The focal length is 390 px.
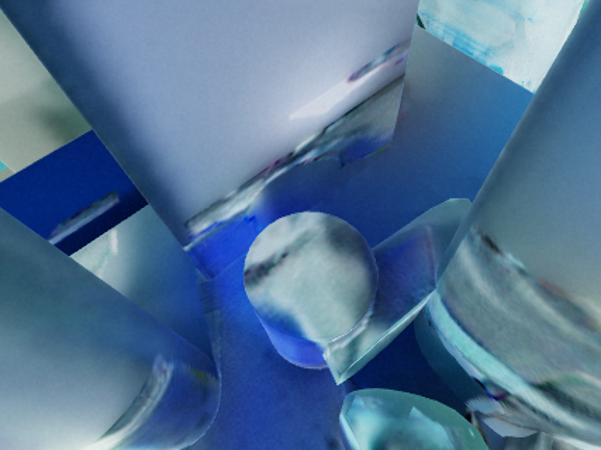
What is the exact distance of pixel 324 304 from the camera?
0.127 m

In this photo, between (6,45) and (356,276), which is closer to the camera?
(356,276)

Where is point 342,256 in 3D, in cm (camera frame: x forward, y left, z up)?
(13.5, -1.4, -1.1)

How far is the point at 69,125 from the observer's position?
1.674 ft

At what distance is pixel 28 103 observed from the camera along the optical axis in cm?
46.0

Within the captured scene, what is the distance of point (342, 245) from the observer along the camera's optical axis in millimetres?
137

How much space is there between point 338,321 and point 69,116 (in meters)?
0.520

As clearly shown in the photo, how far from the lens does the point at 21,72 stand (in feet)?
1.419

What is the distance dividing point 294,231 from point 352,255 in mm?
22

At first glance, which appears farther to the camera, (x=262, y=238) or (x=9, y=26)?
(x=9, y=26)

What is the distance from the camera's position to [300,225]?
14.1cm

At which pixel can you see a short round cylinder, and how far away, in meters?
[311, 277], 0.131 meters

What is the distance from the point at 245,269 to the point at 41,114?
19.01 inches

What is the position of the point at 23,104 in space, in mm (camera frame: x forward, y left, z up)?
(457, 329, 142)

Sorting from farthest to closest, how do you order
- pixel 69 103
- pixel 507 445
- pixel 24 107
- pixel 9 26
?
pixel 69 103 → pixel 24 107 → pixel 9 26 → pixel 507 445

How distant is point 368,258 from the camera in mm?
135

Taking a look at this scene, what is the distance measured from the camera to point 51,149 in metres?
0.522
